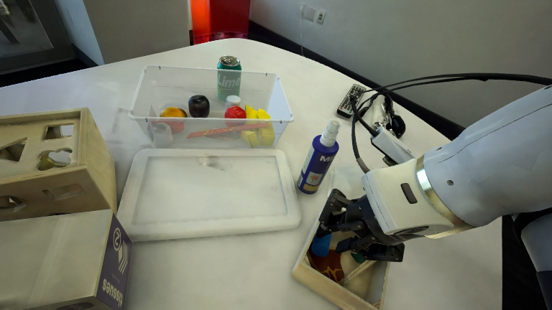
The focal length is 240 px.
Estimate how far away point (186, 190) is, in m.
0.479
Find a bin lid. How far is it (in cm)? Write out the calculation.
Pixel: (263, 199)
Endpoints: (121, 196), (293, 185)
Span in the image = √((293 − 121)² + (196 − 185)²) = 172 px
Real span ≈ 33.5 cm
Depth = focal length × real span / span in the image = 240 × 33.5 / 172 = 46.7 cm
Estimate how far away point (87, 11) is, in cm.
145.5
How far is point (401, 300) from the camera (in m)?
0.415
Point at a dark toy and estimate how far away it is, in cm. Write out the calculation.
Pixel: (197, 102)
Endpoints: (188, 106), (209, 106)
Span in the image = 209 − 188 = 21 px
Real span ≈ 5.2 cm
Depth = focal length × real span / span in the image = 240 × 5.2 / 21 = 59.4 cm
